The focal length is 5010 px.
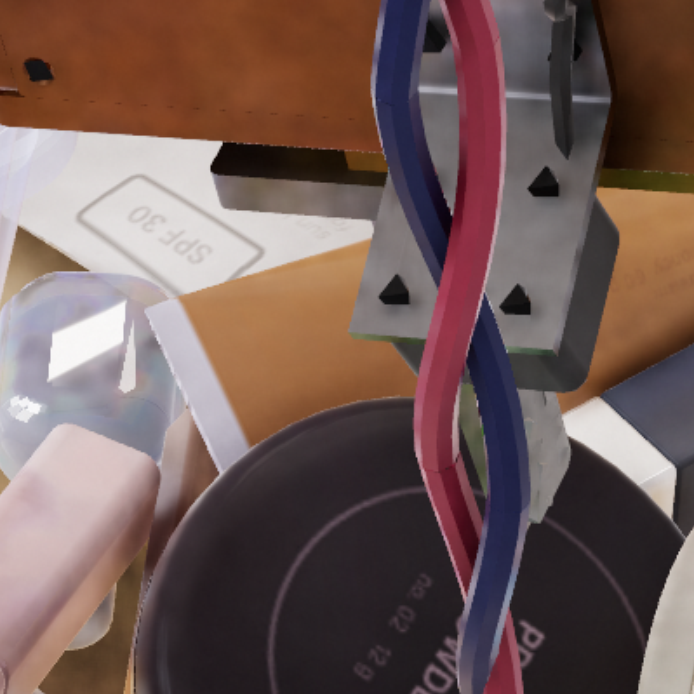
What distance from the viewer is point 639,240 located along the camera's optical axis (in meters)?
0.797

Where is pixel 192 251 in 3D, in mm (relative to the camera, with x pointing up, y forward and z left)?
(16, 833, 26)

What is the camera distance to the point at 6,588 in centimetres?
74.0

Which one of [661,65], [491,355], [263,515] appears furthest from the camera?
[263,515]

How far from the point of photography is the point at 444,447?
1.224ft

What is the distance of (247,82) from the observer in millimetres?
643

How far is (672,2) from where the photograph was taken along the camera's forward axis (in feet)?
1.997

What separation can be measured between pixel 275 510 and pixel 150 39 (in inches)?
4.64

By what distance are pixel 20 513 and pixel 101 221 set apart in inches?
3.94

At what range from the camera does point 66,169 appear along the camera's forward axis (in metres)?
0.855

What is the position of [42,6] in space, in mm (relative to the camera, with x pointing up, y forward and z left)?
(44, 647, 39)

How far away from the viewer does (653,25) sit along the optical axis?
2.009 ft

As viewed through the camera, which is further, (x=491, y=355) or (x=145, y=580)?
(x=145, y=580)

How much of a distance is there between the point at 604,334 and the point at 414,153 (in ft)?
1.465

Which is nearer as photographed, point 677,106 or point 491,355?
point 491,355

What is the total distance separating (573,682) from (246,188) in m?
0.119

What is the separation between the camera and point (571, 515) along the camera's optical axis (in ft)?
2.481
